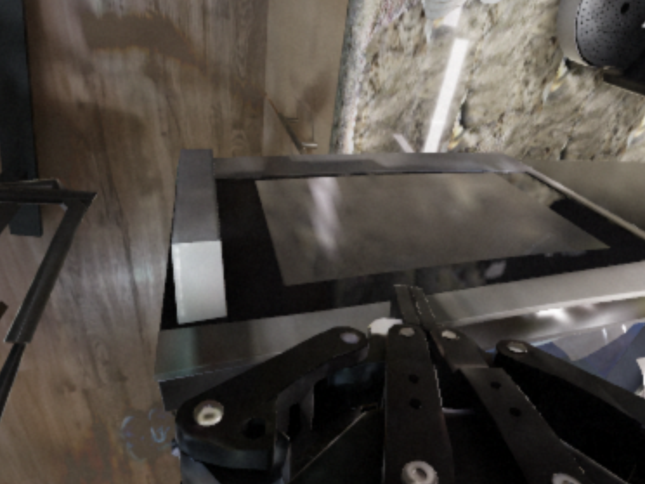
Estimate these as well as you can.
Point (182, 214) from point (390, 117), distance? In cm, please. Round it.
It's about 30 cm.
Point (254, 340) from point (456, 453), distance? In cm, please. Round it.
It's about 13 cm.
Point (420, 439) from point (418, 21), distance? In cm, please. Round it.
It's about 43 cm.
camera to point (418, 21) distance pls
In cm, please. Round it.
I'd estimate 40 cm.
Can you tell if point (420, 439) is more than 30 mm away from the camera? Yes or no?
Yes.
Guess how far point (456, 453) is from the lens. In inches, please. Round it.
The camera is 3 in from point (456, 453).
